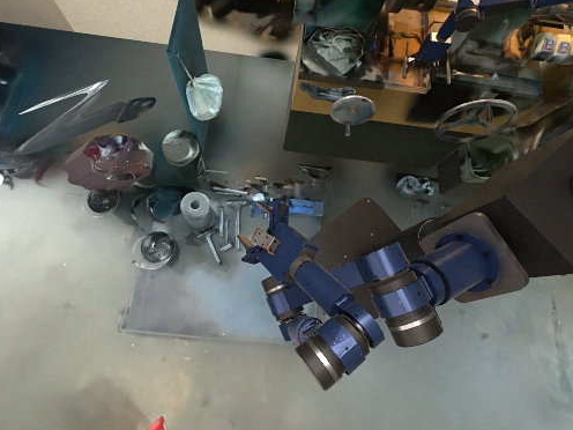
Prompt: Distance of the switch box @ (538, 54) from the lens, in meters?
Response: 1.29

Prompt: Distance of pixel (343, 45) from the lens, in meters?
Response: 1.26

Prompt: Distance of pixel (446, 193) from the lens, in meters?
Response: 2.22

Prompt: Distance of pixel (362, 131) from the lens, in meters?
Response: 1.90

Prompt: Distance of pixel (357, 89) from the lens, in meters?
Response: 1.46

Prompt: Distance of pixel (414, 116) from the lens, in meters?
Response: 1.62

